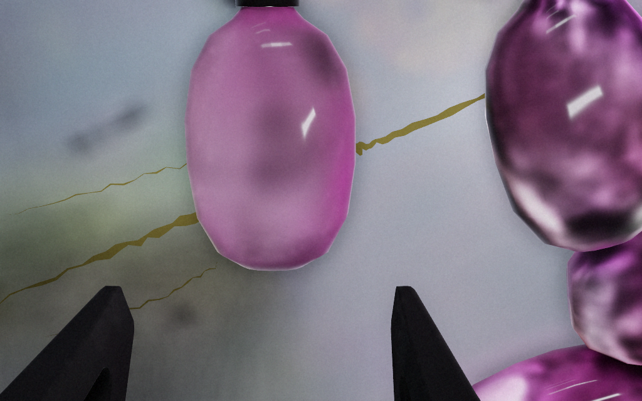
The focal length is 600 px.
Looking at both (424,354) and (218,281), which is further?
(218,281)

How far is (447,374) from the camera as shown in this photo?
9.0 cm

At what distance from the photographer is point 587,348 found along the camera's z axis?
0.527 ft

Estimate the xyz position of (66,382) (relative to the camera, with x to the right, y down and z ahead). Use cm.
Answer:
(-3.9, 2.8, 9.2)

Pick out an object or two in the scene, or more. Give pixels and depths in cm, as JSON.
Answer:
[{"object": "pink bottle", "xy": [283, 96], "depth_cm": 12.9}]

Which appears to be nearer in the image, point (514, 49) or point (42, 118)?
point (514, 49)

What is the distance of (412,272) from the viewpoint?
6.48 inches

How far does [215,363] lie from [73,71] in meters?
0.089

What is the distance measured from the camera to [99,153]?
155mm

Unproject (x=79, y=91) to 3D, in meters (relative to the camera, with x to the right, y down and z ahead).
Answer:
(-0.061, -0.028, 0.151)

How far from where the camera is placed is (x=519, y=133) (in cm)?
13.3

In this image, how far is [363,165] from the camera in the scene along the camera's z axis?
0.156 m

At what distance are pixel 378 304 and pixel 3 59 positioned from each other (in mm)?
116

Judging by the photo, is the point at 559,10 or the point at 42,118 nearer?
the point at 559,10

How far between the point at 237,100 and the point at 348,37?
1.37 inches

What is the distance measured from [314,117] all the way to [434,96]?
0.119ft

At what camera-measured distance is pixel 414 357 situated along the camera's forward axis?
3.72 inches

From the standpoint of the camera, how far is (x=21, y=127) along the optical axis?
0.503ft
